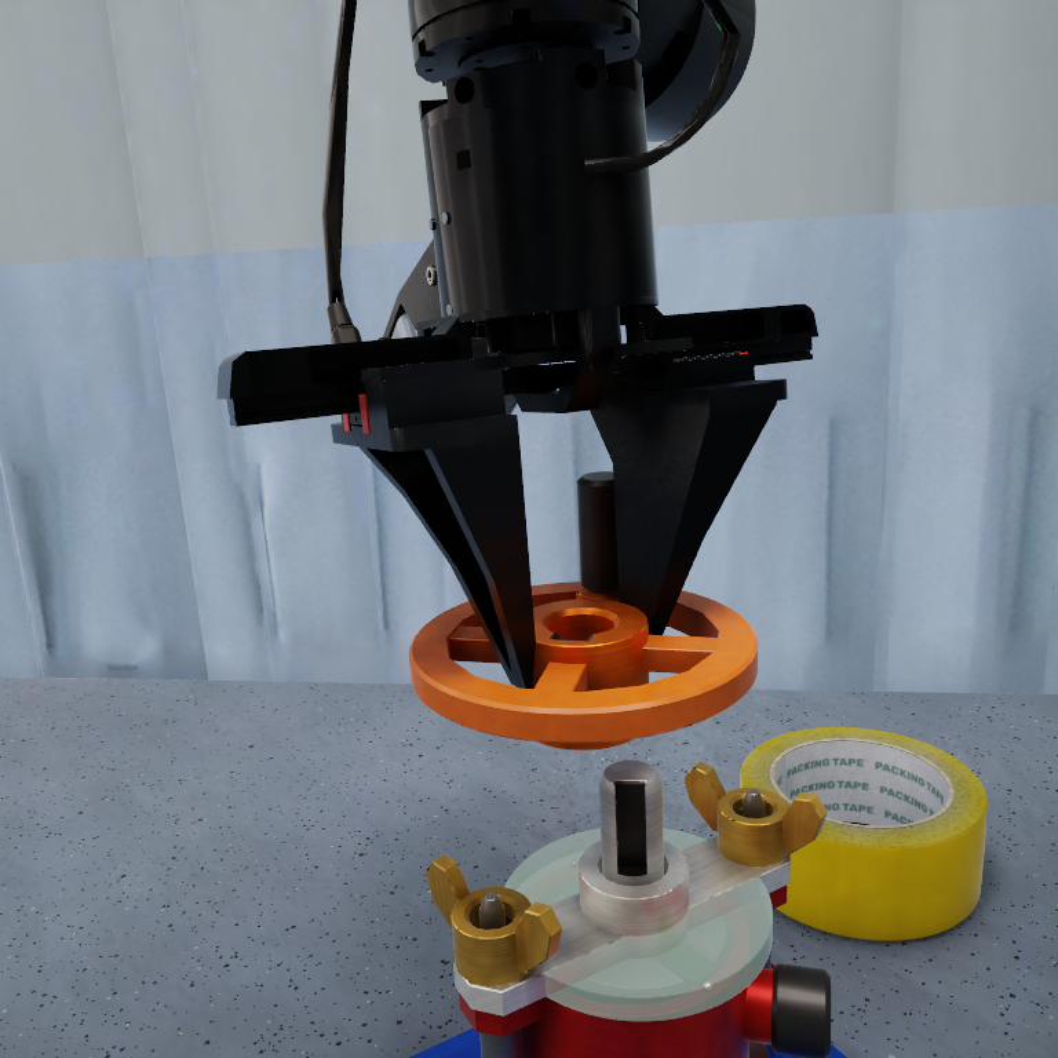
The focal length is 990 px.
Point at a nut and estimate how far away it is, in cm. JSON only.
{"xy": [537, 927], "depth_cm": 25.1}
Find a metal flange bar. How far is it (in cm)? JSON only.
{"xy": [683, 919], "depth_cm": 28.2}
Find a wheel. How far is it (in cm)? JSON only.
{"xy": [609, 706], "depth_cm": 23.0}
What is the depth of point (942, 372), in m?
0.613
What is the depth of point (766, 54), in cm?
57.6
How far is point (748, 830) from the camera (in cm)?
30.0
